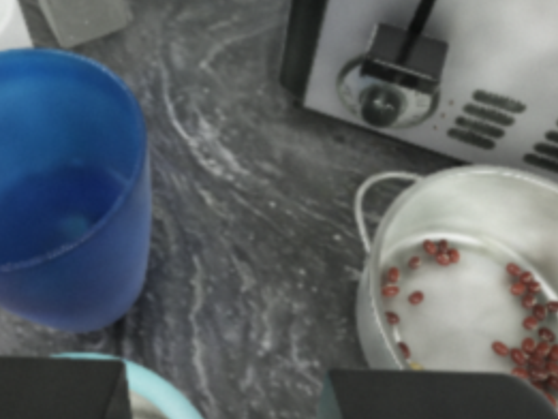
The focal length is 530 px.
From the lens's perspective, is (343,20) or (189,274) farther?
(189,274)

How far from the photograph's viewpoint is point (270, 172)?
0.30m

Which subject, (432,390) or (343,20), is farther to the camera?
(343,20)

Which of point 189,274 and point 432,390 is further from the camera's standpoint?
point 189,274

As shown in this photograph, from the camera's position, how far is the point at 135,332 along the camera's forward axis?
0.26 m

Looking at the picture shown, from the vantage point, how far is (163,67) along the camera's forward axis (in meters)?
0.33

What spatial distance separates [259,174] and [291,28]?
0.274ft

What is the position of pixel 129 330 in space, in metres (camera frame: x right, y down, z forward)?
(-0.074, 0.058, 0.255)

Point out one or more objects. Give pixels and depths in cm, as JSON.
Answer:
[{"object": "blue cup", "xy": [28, 206], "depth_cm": 24.1}]

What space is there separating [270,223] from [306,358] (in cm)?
7.2

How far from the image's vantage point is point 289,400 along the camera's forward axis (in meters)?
0.25

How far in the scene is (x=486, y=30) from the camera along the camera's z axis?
0.23m

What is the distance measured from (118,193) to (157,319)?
65 mm

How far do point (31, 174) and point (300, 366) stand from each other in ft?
0.51

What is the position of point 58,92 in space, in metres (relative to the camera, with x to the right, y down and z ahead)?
(-0.087, -0.046, 0.195)

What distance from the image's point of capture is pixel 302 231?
0.29 m

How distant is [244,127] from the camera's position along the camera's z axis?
0.32 metres

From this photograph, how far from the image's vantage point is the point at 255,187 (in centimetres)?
29.9
